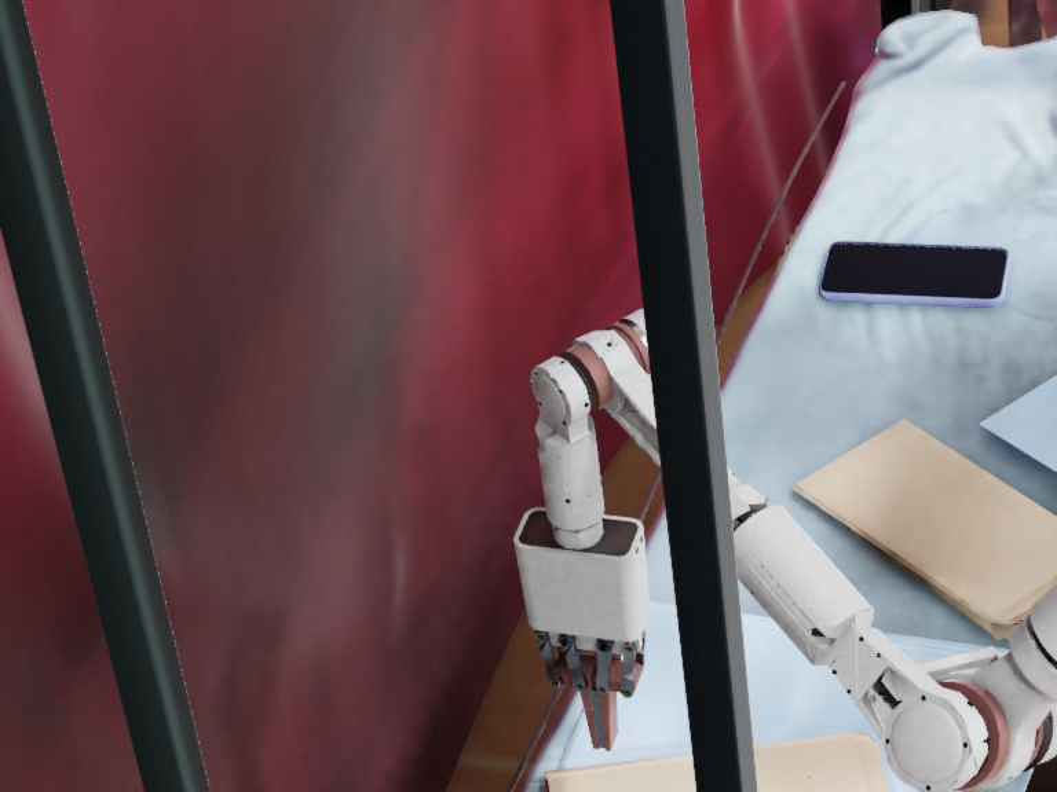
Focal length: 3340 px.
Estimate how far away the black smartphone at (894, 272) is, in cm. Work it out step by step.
Actual span ~ 16.1 cm
Endpoints: (823, 270), (1005, 277)
Span in the image = sqrt((1005 - 823)**2 + (277 - 270)**2) = 182 px
Distance from the camera = focal length * actual span / span in the image = 3340 * 16.1 / 182 = 295.5 cm
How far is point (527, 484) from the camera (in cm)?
330.8
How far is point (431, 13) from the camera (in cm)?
292.6
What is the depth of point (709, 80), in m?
3.497
